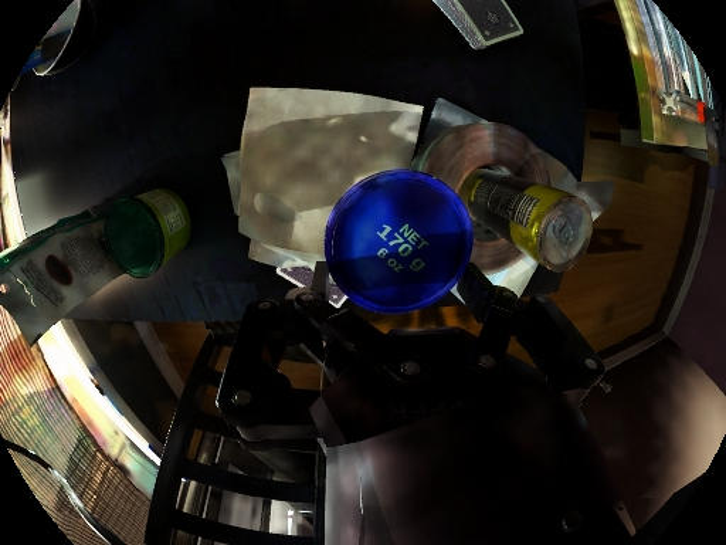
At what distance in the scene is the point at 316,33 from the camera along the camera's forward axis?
0.19 m

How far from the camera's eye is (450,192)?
0.449 ft

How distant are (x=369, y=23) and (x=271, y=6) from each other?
104 millimetres

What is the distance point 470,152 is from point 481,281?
0.14 m

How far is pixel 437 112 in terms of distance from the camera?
0.759 feet

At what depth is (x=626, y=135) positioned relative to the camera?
12.67 inches

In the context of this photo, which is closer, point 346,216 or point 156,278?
point 346,216

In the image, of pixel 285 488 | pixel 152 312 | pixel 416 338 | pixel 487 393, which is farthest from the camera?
pixel 285 488

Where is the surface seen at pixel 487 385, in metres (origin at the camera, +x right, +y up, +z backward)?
(0.040, -0.036, -0.077)

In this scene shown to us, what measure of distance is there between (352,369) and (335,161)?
20.8 centimetres

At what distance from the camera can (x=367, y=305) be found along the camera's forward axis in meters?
0.17

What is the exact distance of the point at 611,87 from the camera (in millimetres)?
604

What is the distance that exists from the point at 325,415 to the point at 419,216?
10.9 centimetres

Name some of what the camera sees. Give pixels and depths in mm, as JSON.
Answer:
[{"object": "blue round lid", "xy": [375, 226], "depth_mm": 143}, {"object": "can", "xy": [567, 227], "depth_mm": 145}, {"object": "green lid", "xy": [138, 246], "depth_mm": 209}, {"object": "paper", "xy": [367, 138], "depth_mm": 236}]

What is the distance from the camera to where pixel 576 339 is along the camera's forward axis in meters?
0.09

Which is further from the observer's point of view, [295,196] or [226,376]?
[295,196]

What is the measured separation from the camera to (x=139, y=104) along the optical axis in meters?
0.20

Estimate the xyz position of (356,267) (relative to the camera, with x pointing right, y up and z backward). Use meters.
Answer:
(-0.004, 0.003, -0.154)
